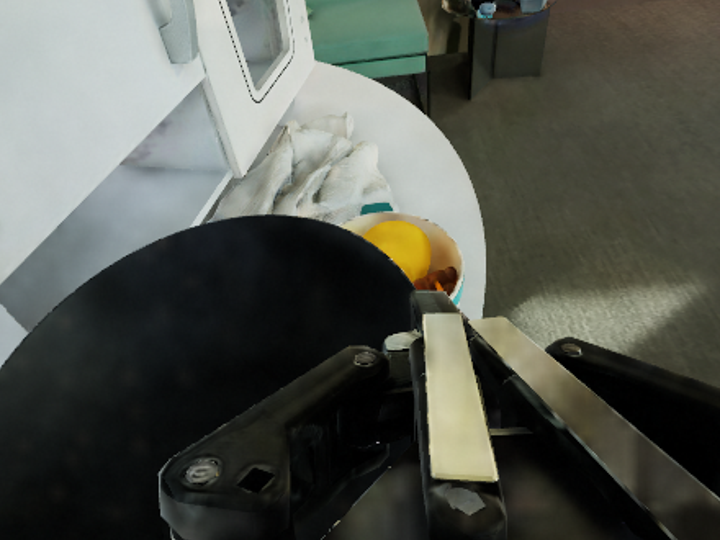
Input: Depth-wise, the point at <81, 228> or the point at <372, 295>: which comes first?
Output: The point at <372, 295>.
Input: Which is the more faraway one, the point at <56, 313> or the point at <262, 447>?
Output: The point at <56, 313>.
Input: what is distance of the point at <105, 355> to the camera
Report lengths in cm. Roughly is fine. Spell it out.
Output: Twenty-three centimetres.
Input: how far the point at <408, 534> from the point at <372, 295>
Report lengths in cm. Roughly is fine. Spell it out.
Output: Fourteen centimetres.
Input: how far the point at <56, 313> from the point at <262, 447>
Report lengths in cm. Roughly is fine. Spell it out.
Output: Sixteen centimetres.
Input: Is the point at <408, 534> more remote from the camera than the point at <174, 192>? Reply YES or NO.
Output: NO.
